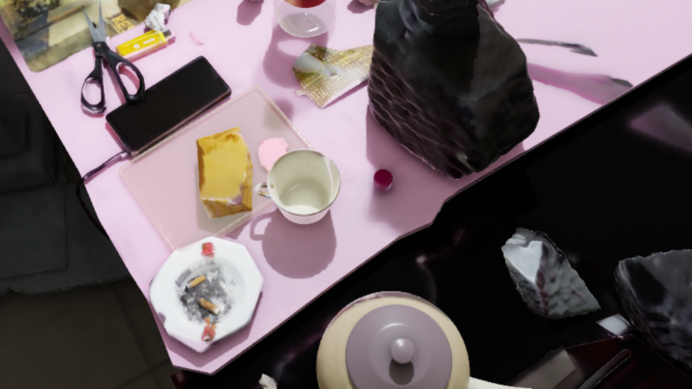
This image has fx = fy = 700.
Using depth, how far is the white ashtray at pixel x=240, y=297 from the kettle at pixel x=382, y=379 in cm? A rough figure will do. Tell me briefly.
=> Somewhere around 22cm.
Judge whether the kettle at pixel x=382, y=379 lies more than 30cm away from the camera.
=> Yes
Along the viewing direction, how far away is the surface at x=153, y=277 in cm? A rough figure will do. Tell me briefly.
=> The depth is 85cm.
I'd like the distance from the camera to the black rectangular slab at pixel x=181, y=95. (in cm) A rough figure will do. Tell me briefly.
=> About 96cm from the camera.
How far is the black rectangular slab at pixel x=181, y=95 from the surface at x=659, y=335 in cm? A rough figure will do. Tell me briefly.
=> Roughly 68cm.
